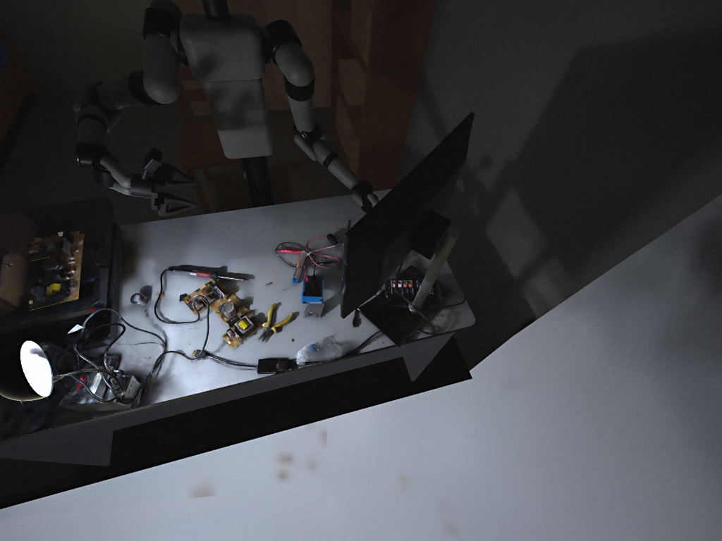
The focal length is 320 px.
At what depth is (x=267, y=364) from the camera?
91.8 cm

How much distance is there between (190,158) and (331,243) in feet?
3.838

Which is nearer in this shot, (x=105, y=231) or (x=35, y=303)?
(x=35, y=303)

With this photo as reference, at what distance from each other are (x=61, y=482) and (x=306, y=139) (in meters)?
1.698

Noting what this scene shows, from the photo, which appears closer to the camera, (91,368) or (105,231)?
(91,368)

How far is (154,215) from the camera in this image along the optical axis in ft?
6.981

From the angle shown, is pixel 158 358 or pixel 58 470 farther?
pixel 58 470

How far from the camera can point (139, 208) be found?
2.153 metres

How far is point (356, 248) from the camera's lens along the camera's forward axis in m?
0.584

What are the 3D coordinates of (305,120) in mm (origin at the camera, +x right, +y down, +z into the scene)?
(-182, -496, 1068)

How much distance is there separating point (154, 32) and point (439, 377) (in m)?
1.731

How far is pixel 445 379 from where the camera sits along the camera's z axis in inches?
66.82

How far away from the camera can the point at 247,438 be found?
1473mm

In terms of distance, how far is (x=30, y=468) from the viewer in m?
1.348

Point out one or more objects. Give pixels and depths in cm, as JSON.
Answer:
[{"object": "black adapter", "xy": [267, 363], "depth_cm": 91.9}, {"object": "black monitor", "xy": [407, 220], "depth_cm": 66.4}, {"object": "clear plastic bag", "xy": [326, 346], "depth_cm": 96.1}, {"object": "desk lamp", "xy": [28, 404], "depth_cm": 78.9}, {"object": "circuit board", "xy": [213, 291], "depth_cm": 102.6}]

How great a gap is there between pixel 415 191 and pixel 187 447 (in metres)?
1.502

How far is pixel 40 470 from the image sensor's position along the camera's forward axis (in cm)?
134.6

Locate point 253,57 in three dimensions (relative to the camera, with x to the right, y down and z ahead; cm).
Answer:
(-29.0, -57.6, 87.5)
